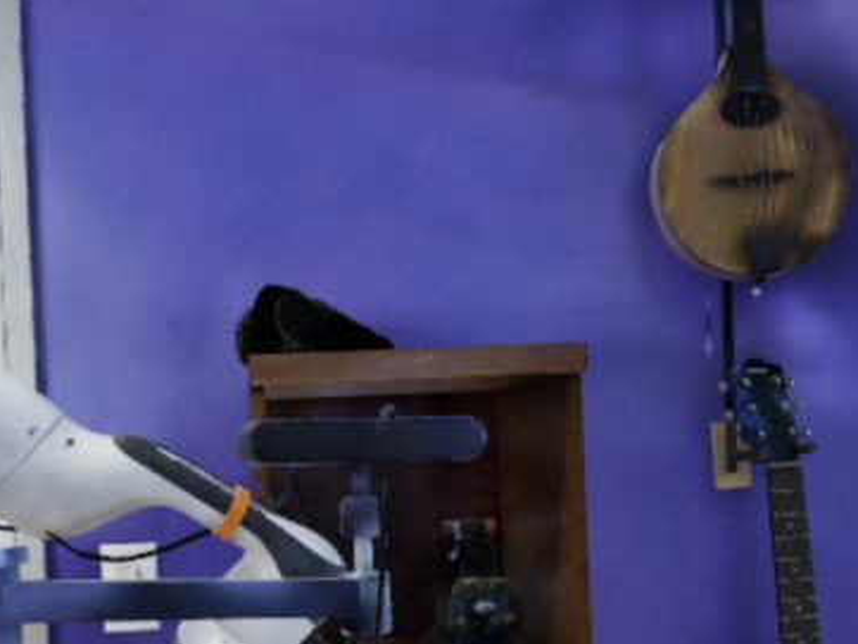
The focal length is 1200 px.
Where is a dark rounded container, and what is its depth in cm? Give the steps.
Position in the image: (486, 623)
Opposite edges: (446, 615), (522, 615)
Size in pixels = 522 − 446 = 76 px
Real size ≈ 9.7 cm
Distance = focal length × real size / size in pixels = 1200 × 9.7 / 76 = 153.2 cm
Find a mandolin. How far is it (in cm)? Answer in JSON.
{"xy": [790, 158], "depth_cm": 162.5}
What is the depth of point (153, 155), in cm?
172.6
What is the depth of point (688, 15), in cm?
175.7
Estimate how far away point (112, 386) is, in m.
1.724
